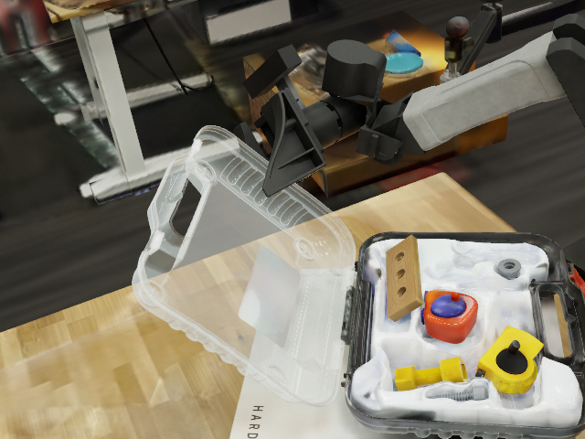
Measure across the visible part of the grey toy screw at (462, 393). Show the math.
Physical size: about 4.5 cm
Edges: (435, 395), (484, 392)
Apparent size = sqrt((484 - 435)^2 + (395 - 392)^2) = 49 px
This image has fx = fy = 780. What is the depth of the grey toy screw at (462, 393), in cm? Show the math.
Distance = focal length * physical size / apparent size = 780 * 4.5 / 49 = 71.6 cm
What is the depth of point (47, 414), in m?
1.01
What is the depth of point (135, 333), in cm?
110.3
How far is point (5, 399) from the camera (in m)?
1.04
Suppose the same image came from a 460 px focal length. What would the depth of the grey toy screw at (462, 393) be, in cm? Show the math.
Distance = focal length * physical size / apparent size = 460 * 4.5 / 49 = 42.2 cm
